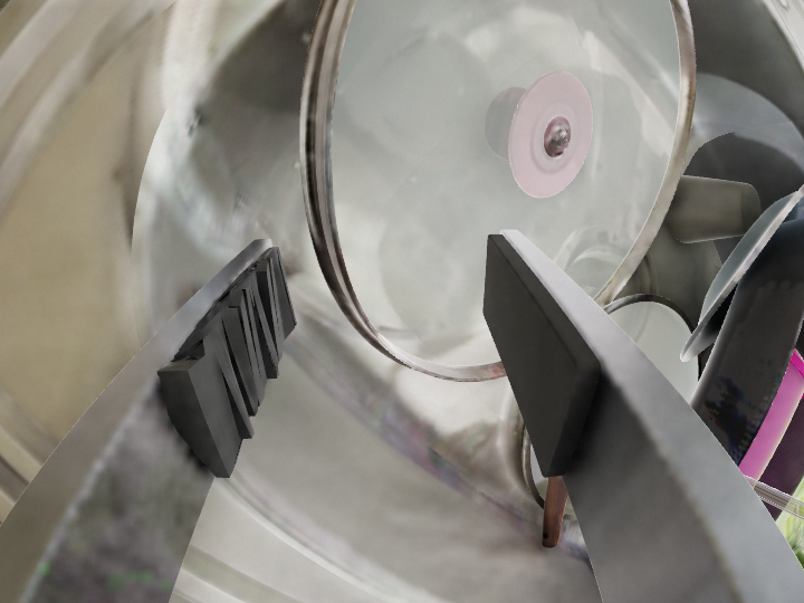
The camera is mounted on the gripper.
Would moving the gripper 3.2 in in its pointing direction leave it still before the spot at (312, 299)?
yes
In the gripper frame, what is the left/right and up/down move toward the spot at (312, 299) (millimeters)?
The alignment correction needed for the spot at (312, 299) in gripper coordinates is 41 mm left and 60 mm down.
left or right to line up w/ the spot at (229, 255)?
It's left for the spot at (229, 255).
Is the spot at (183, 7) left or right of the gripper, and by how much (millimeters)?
46 mm left to line up with the spot at (183, 7).
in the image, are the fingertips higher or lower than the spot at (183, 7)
The fingertips are lower in the image.
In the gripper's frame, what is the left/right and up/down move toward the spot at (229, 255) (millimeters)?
The sideways and vertical offset from the gripper's axis to the spot at (229, 255) is 58 mm left and 12 mm down.
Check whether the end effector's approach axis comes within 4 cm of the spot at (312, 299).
no
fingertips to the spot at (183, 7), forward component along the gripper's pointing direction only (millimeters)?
Close to 10 mm.
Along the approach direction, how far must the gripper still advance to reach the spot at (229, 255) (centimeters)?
5.0 cm in the pointing direction.
